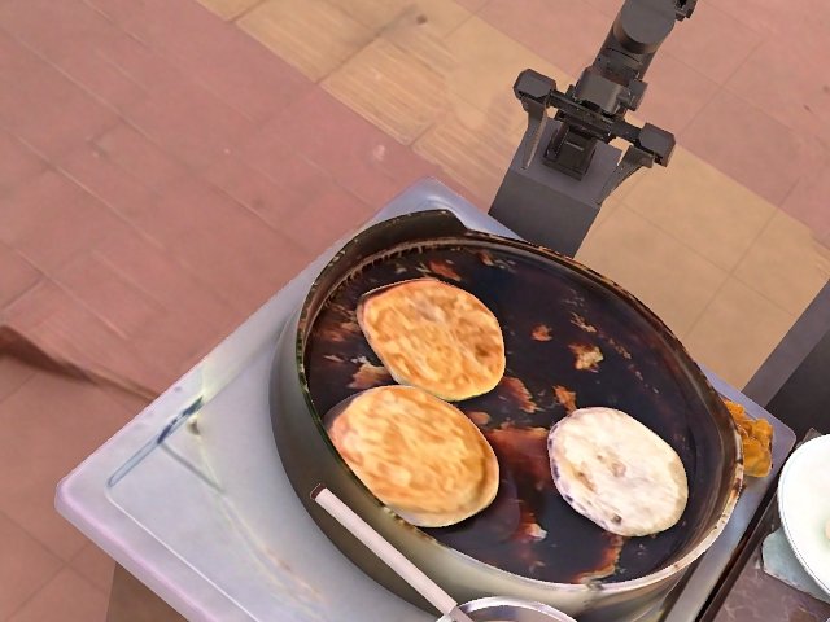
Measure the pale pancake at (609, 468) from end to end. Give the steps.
Physical size ≈ 17.8 cm
Opposite edges: (551, 429), (680, 515)
Size in the image = √((680 − 551)² + (515 − 429)²) = 155 px
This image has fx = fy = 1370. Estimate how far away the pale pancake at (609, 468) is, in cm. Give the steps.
Distance from the camera = focal length × physical size / size in the image = 1370 × 17.8 / 155 = 157.3 cm
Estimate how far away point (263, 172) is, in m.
2.779
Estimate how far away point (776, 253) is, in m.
3.035
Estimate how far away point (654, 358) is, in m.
1.751
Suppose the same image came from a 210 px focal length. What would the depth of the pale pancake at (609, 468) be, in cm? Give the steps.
Distance from the camera = focal length × physical size / size in the image = 210 × 17.8 / 155 = 24.1 cm
